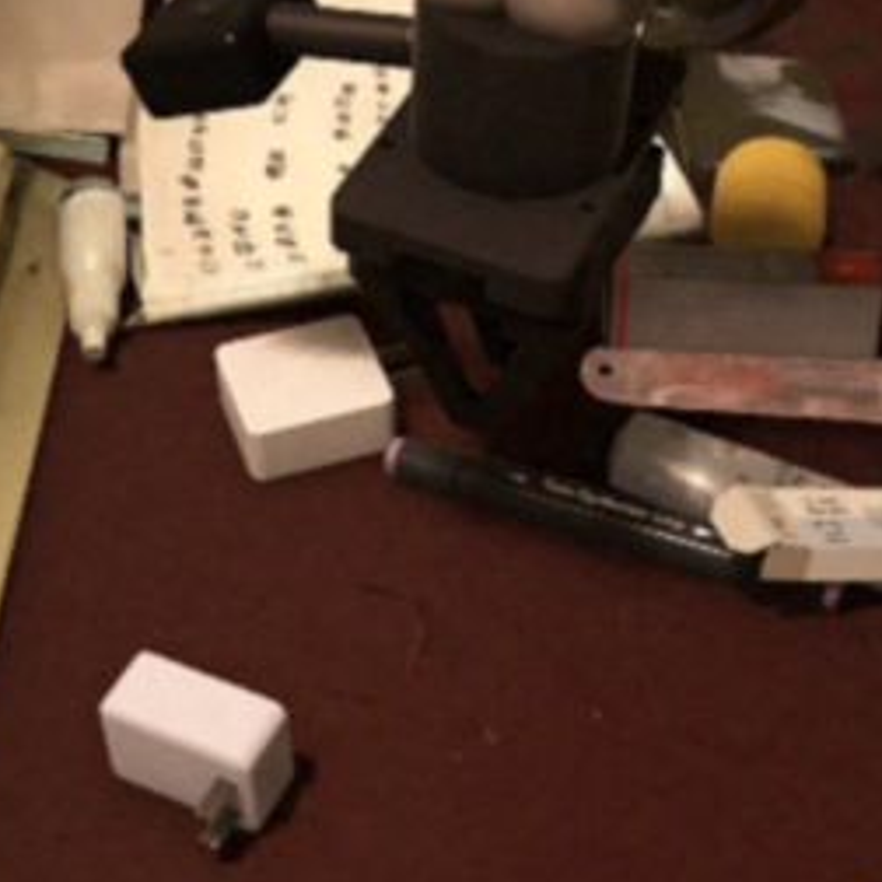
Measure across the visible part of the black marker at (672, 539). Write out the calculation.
Real size ~ 14.8 cm
Edge pixels: (385, 455), (839, 588)
Apparent size = sqrt((839 - 385)**2 + (588 - 455)**2) = 473 px
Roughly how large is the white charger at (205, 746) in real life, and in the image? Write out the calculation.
Real size ~ 5.4 cm
Edge pixels: (119, 682), (276, 800)
Apparent size = sqrt((276 - 119)**2 + (800 - 682)**2) = 196 px
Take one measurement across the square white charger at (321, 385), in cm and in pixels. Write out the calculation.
Real size ~ 4.7 cm
Edge pixels: (307, 326), (341, 461)
Apparent size = sqrt((341 - 307)**2 + (461 - 326)**2) = 139 px
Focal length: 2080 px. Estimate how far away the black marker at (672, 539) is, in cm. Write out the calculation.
Distance = focal length * real size / apparent size = 2080 * 14.8 / 473 = 65.1 cm
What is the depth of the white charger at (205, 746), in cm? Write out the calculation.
Distance = focal length * real size / apparent size = 2080 * 5.4 / 196 = 57.3 cm
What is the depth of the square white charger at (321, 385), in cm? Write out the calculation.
Distance = focal length * real size / apparent size = 2080 * 4.7 / 139 = 70.3 cm
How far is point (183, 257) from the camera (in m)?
0.74
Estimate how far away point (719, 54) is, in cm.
80.9
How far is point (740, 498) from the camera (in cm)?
62.1
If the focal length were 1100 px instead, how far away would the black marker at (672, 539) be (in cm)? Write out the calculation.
Distance = focal length * real size / apparent size = 1100 * 14.8 / 473 = 34.4 cm
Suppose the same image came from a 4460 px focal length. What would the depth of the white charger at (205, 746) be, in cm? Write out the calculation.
Distance = focal length * real size / apparent size = 4460 * 5.4 / 196 = 122.9 cm
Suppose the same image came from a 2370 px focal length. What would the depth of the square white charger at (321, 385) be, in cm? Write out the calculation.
Distance = focal length * real size / apparent size = 2370 * 4.7 / 139 = 80.1 cm
